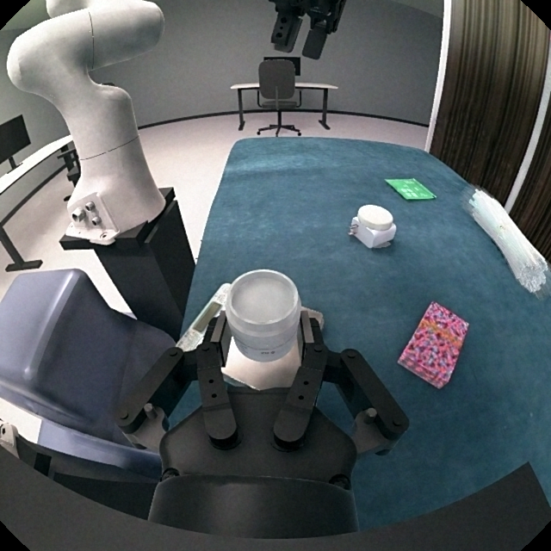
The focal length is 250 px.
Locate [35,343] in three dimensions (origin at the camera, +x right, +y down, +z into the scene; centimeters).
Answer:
(-29.9, 8.5, 20.8)

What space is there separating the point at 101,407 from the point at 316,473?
0.392m

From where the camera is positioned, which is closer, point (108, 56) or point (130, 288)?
point (108, 56)

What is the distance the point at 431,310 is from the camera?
258 millimetres

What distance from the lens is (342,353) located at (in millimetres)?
133

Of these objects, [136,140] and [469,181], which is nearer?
[136,140]

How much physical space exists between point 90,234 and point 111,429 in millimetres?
336

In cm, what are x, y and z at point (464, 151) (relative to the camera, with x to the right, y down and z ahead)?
(79.5, -52.0, 77.2)

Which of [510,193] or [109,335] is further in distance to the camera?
[510,193]

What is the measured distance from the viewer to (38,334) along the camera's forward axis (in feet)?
0.712

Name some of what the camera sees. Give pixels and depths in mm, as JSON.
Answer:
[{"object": "green flat packet", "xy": [411, 187], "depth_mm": 505}, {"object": "white round tub", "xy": [263, 330], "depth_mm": 145}, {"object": "pink patterned card deck", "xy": [443, 339], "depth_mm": 230}, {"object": "white power adapter", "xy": [359, 231], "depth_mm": 365}]

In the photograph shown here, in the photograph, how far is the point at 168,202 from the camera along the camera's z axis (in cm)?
45.9

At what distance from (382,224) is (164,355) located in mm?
320

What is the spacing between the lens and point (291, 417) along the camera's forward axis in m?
0.090

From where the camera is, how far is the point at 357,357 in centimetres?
12.9

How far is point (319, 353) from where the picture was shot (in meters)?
0.134

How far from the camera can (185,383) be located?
0.443ft

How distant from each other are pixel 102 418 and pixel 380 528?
17.76 inches
